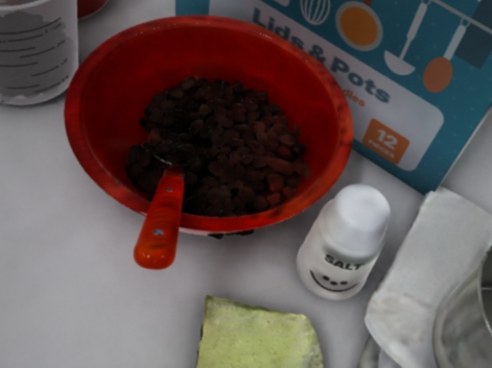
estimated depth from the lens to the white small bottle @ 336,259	12.4 inches
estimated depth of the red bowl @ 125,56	14.3 inches
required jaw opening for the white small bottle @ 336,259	1.6 inches
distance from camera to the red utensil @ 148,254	9.1 inches
